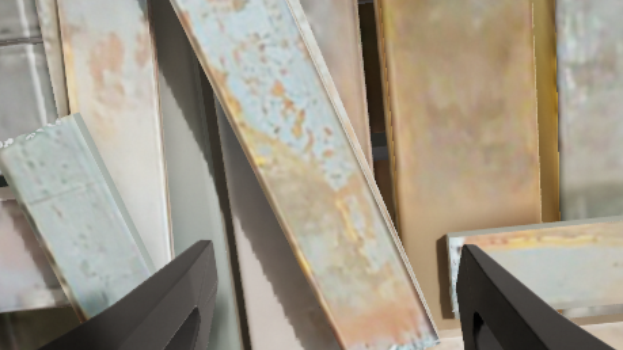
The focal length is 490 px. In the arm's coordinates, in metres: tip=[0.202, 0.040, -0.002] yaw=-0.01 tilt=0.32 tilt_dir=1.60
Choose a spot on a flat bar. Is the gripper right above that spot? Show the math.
Flat bar: at (109, 0)
Going straight down, the gripper lands at: (342, 166)
Gap right in the picture ≈ -0.105 m
Gap up in the picture ≈ 0.068 m
Picture right, in the arm's axes = (cos(yaw), sin(yaw)) = (cos(-0.01), sin(-0.01)) = (1.000, -0.010)
Picture up, in the arm's axes = (-sin(yaw), cos(yaw)) = (0.010, 1.000)
Move = gap right × picture right + gap up × picture up = -0.105 × (1.000, -0.010) + 0.068 × (0.010, 1.000) = (-0.104, 0.069) m
Target = tip + move = (0.202, 0.040) + (-0.104, 0.069) = (0.098, 0.109) m
Distance to move = √((-0.104)² + 0.069²) = 0.125 m
Lined up (within 0.02 m)? 0.125 ≥ 0.02, so no
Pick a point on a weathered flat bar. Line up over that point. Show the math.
Weathered flat bar: at (103, 228)
Going straight down, the gripper lands at: (342, 166)
Gap right in the picture ≈ -0.111 m
Gap up in the picture ≈ -0.035 m
Picture right, in the arm's axes = (cos(yaw), sin(yaw)) = (cos(-0.01), sin(-0.01)) = (1.000, -0.010)
Picture up, in the arm's axes = (-sin(yaw), cos(yaw)) = (0.010, 1.000)
Move = gap right × picture right + gap up × picture up = -0.111 × (1.000, -0.010) + (-0.035) × (0.010, 1.000) = (-0.111, -0.034) m
Target = tip + move = (0.202, 0.040) + (-0.111, -0.034) = (0.091, 0.006) m
Distance to move = √((-0.111)² + (-0.034)²) = 0.116 m
Lined up before moving (within 0.02 m)? 0.116 ≥ 0.02, so no
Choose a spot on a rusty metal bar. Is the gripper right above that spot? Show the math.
Rusty metal bar: at (373, 305)
Going straight down, the gripper lands at: (342, 166)
Gap right in the picture ≈ 0.016 m
Gap up in the picture ≈ -0.063 m
Picture right, in the arm's axes = (cos(yaw), sin(yaw)) = (cos(-0.01), sin(-0.01)) = (1.000, -0.010)
Picture up, in the arm's axes = (-sin(yaw), cos(yaw)) = (0.010, 1.000)
Move = gap right × picture right + gap up × picture up = 0.016 × (1.000, -0.010) + (-0.063) × (0.010, 1.000) = (0.015, -0.063) m
Target = tip + move = (0.202, 0.040) + (0.015, -0.063) = (0.217, -0.023) m
Distance to move = √(0.015² + (-0.063)²) = 0.065 m
Lined up (within 0.02 m)? 0.065 ≥ 0.02, so no
